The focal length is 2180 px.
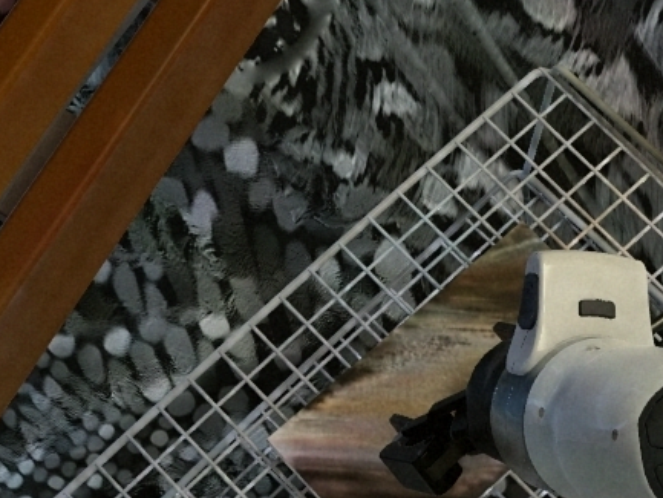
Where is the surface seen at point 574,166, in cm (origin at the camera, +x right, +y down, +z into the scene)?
(20.5, -7.0, 182.8)

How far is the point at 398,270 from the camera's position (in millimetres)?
1795

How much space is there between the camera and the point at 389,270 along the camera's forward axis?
179.6cm

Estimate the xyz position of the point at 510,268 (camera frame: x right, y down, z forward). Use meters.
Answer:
(0.117, 0.013, 1.422)

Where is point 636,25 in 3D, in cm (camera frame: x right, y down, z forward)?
(26.2, -19.2, 186.7)

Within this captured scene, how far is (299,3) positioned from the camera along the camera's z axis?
186.9 cm

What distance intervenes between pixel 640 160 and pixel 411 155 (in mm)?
377

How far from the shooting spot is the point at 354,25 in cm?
186.4

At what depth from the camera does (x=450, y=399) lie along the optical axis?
4.125ft

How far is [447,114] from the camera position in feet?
6.023

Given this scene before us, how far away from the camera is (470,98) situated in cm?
184.5

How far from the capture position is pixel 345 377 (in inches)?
55.04

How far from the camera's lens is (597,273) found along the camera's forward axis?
1.150 m
